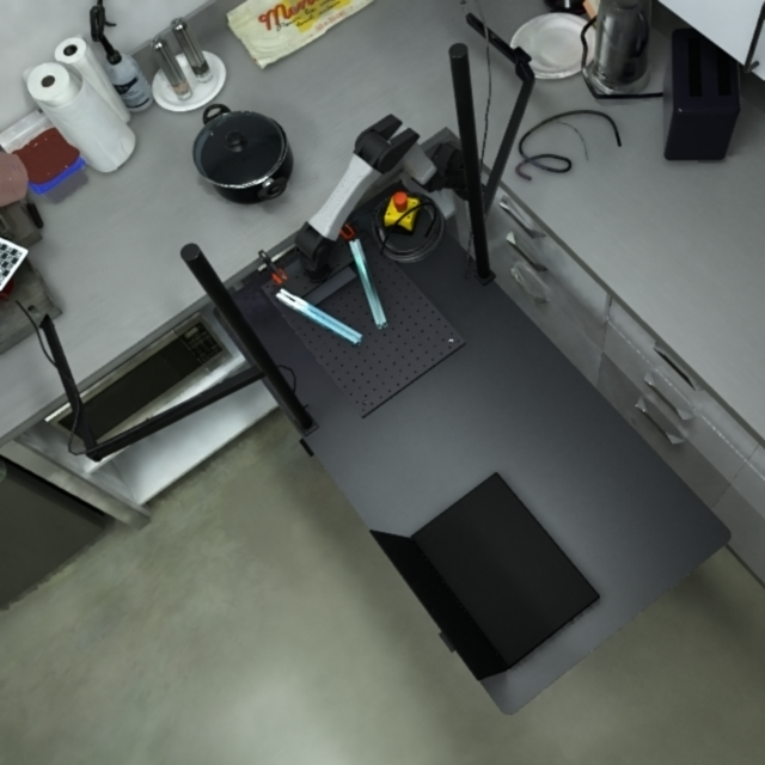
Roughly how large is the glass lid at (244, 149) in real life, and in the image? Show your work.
Real span ≈ 24.7 cm
Edges: (192, 149), (284, 149)
Apparent span = 284 - 192 = 92 px
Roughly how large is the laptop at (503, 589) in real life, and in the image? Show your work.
Real span ≈ 33.8 cm
Edges: (445, 510), (542, 643)
Apparent span = √((542 - 445)² + (643 - 510)²) = 165 px
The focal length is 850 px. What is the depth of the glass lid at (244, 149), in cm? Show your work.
Distance = focal length · real span / apparent span = 850 · 24.7 / 92 = 228.2 cm
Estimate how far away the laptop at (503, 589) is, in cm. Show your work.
Distance = focal length · real span / apparent span = 850 · 33.8 / 165 = 174.1 cm
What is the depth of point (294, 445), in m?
3.034
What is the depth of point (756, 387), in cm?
190.5
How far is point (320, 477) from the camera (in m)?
2.969
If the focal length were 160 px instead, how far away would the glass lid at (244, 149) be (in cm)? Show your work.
Distance = focal length · real span / apparent span = 160 · 24.7 / 92 = 43.0 cm
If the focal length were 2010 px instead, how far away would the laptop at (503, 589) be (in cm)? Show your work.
Distance = focal length · real span / apparent span = 2010 · 33.8 / 165 = 411.7 cm
